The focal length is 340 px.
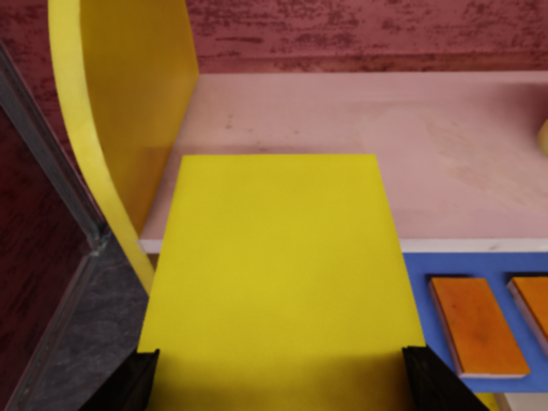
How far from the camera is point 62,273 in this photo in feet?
2.19

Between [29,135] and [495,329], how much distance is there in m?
0.73

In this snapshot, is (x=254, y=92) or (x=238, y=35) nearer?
(x=254, y=92)

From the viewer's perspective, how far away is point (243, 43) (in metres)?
0.47

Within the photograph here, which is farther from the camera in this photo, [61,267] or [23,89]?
[61,267]

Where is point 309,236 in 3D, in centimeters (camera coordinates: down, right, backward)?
(0.9, 1.1, -10.1)

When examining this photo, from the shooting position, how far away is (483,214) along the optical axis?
0.615 feet

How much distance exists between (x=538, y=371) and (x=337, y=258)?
0.43 metres

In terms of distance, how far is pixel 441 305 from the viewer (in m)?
0.41

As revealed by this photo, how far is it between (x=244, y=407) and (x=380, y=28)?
48.8 cm

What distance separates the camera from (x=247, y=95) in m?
0.28

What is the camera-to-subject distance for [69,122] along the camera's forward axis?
0.13 meters

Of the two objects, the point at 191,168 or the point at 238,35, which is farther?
the point at 238,35

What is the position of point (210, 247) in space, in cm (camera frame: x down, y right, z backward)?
(1.2, -1.9, -9.9)

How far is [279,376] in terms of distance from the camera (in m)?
0.08

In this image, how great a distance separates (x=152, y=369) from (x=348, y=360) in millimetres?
46

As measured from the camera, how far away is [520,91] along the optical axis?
0.29 m
